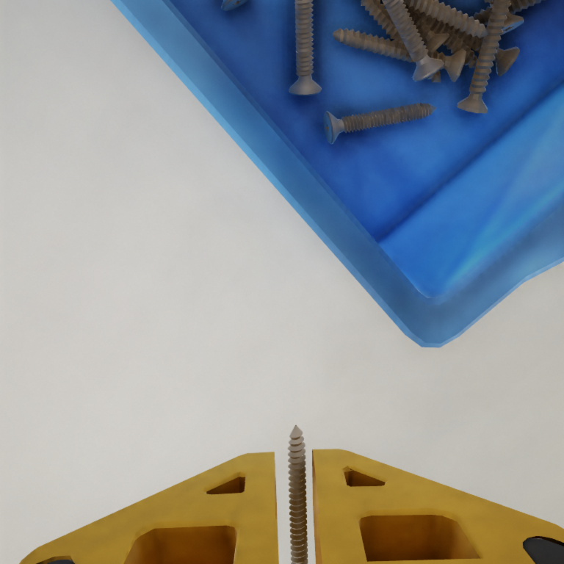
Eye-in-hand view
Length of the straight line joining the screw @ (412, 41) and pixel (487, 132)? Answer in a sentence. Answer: Pixel (487, 132) lies at a distance from the screw @ (412, 41) of about 29mm.
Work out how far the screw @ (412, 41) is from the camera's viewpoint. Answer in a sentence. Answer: The scene depth at the screw @ (412, 41) is 124mm.
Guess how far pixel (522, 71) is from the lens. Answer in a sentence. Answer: The depth of pixel (522, 71) is 137mm.
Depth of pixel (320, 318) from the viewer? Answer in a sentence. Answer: Measured from the camera, pixel (320, 318) is 152mm away.
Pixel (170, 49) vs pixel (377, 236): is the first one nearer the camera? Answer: yes
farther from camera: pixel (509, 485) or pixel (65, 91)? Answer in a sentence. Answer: Seen from the camera, of pixel (509, 485) and pixel (65, 91) the further one is pixel (509, 485).
